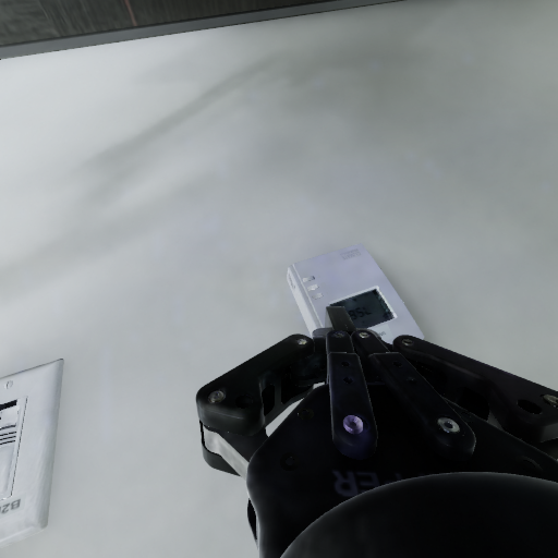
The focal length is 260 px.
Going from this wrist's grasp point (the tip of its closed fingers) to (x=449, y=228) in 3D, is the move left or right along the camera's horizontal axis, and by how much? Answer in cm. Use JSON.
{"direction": "right", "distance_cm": 16.4}

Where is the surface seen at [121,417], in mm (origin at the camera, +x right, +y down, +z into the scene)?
(-125, 110, 205)

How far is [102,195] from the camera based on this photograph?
35.7cm

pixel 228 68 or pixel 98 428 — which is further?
pixel 228 68

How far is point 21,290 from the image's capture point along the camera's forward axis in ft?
0.902

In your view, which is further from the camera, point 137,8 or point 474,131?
point 137,8

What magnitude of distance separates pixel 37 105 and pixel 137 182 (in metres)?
0.382

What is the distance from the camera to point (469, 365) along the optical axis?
0.333 ft

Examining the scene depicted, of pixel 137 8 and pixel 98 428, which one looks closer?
pixel 98 428

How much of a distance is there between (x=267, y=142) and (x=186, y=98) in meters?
0.235

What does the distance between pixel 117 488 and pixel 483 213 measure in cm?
44.8

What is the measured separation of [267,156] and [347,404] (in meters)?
0.391

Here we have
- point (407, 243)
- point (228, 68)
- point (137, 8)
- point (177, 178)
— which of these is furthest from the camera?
point (137, 8)

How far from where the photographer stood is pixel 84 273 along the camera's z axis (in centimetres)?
28.5

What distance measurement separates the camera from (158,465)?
18.7 centimetres

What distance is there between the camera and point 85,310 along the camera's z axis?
0.851ft

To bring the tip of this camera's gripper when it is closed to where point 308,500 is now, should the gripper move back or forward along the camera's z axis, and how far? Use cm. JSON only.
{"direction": "back", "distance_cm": 11.4}

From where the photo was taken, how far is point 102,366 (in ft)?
0.747

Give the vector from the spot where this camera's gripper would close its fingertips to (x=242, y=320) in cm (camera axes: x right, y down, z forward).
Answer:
(-7.2, 1.3, 7.5)

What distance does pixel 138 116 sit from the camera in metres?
0.480

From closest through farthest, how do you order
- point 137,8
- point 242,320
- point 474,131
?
point 242,320, point 474,131, point 137,8

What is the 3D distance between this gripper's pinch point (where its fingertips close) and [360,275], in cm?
8.4

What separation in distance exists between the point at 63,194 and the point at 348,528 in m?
0.474

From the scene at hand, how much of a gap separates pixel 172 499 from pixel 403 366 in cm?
18.7

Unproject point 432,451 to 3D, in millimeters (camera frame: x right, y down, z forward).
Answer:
(41, 47, 70)

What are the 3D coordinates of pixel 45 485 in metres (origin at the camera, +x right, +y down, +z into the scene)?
(-0.164, 0.145, 0.181)

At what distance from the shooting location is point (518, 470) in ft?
0.212
